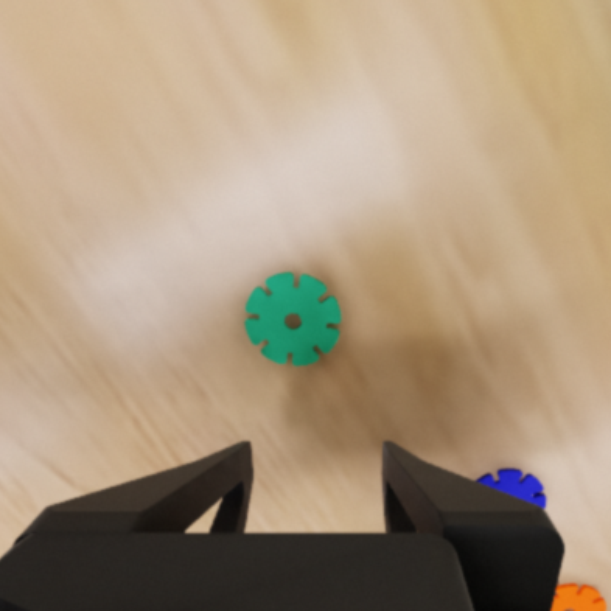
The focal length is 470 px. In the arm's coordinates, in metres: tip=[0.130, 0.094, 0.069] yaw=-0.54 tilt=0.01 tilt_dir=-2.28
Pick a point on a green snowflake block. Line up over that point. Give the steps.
Green snowflake block: at (299, 303)
Spot straight below the gripper: (320, 421)
Gap right in the image ≈ -0.007 m
Gap up in the image ≈ 0.046 m
Image right, in the arm's axes = (cos(yaw), sin(yaw)) = (cos(-0.54), sin(-0.54)) = (0.858, -0.514)
Image up, in the arm's axes = (-sin(yaw), cos(yaw)) = (0.514, 0.858)
Move = gap right × image right + gap up × image up = -0.007 × (0.858, -0.514) + 0.046 × (0.514, 0.858) = (0.018, 0.043) m
New position = tip + move = (0.130, 0.094) + (0.018, 0.043) = (0.148, 0.137) m
Distance to move = √(0.018² + 0.043²) = 0.047 m
Lined up before the move (within 0.02 m)? 0.047 ≥ 0.02, so no
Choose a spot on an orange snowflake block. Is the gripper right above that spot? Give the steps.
Orange snowflake block: at (586, 607)
Spot straight below the gripper: (320, 421)
Gap right in the image ≈ 0.118 m
Gap up in the image ≈ -0.092 m
Image right, in the arm's axes = (cos(yaw), sin(yaw)) = (cos(-0.54), sin(-0.54)) = (0.858, -0.514)
Image up, in the arm's axes = (-sin(yaw), cos(yaw)) = (0.514, 0.858)
Move = gap right × image right + gap up × image up = 0.118 × (0.858, -0.514) + (-0.092) × (0.514, 0.858) = (0.054, -0.140) m
New position = tip + move = (0.130, 0.094) + (0.054, -0.140) = (0.184, -0.046) m
Distance to move = √(0.054² + (-0.140)²) = 0.150 m
Lined up (within 0.02 m)? 0.150 ≥ 0.02, so no
